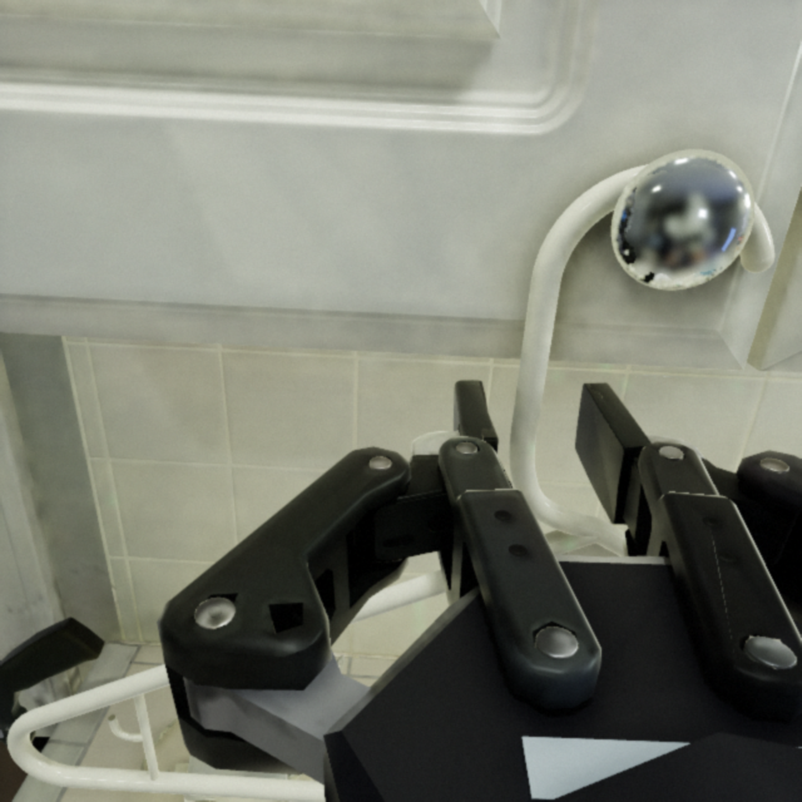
To be in line with the point at (330, 426), the fingertips should slide 10.6 cm left.
Measured along the approach axis, the fingertips are short of the point at (330, 426) by 31.1 cm.
To point right at the point at (330, 426), the image-frame shift for the gripper is down.
